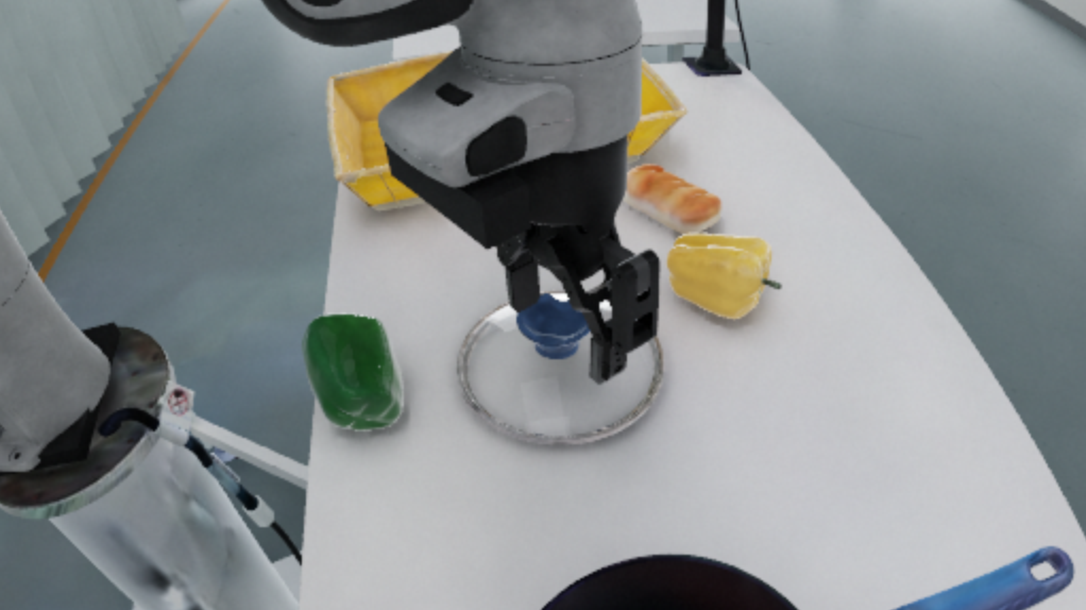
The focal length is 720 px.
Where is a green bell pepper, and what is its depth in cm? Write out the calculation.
Pixel: (366, 390)
Opposite edges: (342, 312), (364, 431)
Span in pixels = √((364 − 342)² + (431 − 312)²) = 121 px
Real span ≈ 9.3 cm
Distance = focal length × real span ÷ span in pixels = 720 × 9.3 ÷ 121 = 55.3 cm
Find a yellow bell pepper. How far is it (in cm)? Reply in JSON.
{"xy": [721, 283], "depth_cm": 56.1}
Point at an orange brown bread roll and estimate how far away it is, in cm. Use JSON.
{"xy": [670, 207], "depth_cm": 67.2}
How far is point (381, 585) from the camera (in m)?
0.476
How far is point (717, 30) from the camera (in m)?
0.891
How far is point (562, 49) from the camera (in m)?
0.278
